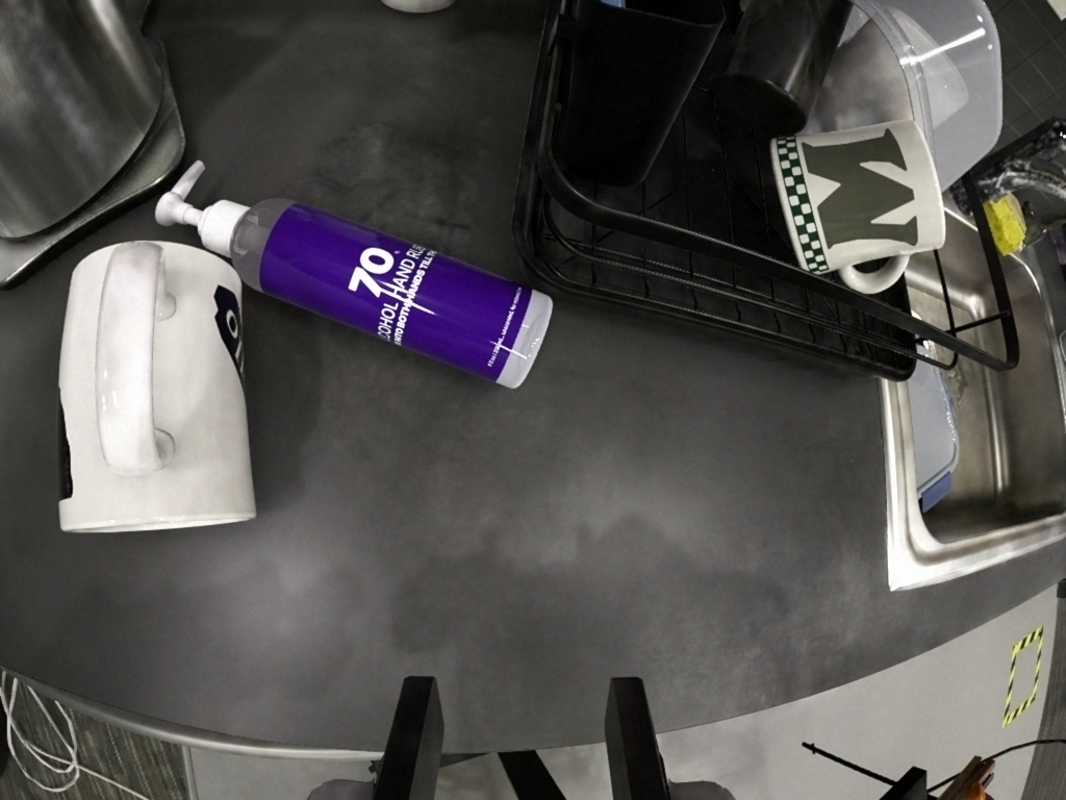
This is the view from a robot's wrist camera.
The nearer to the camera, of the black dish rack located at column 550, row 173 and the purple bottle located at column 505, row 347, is the black dish rack.
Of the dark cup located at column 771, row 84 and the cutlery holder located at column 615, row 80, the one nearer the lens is the cutlery holder.
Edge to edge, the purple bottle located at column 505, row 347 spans 4.5 cm.
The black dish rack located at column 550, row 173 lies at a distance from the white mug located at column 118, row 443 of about 15.1 cm.
